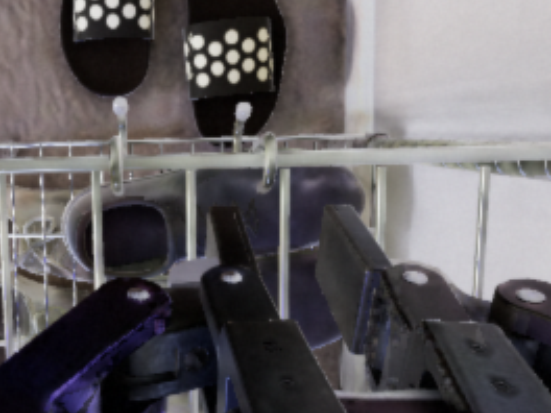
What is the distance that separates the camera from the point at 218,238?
148 mm

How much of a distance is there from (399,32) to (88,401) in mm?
630

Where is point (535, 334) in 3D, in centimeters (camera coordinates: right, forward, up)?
(4.4, 12.5, -2.3)

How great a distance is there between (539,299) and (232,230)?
0.204 feet

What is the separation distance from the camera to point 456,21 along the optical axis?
567 mm

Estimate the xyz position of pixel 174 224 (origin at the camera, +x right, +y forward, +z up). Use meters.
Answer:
(-0.088, 0.544, -0.015)

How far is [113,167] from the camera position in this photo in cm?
19.1

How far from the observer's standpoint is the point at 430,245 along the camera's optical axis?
623 mm

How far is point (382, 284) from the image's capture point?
131 mm

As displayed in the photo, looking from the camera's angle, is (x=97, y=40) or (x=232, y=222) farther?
(x=97, y=40)

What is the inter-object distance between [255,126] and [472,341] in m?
0.674

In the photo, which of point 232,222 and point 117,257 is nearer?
point 232,222

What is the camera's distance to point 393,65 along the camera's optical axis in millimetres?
694

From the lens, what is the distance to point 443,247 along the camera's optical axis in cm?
60.0

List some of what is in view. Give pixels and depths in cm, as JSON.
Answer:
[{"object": "metal hook", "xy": [115, 144], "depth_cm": 19.2}]

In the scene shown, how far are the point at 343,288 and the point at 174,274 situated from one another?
4.1 centimetres

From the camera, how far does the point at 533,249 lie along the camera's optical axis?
47.6 centimetres
